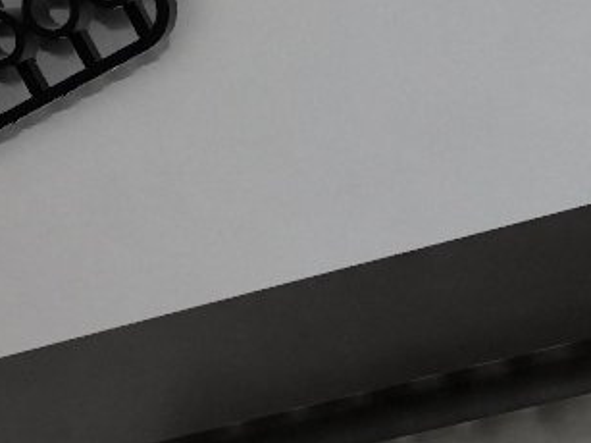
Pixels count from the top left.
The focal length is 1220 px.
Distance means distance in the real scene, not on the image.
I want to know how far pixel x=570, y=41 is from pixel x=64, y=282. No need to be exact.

13 cm.

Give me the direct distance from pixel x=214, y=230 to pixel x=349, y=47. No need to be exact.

5 cm.

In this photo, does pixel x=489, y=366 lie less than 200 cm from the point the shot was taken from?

Yes.

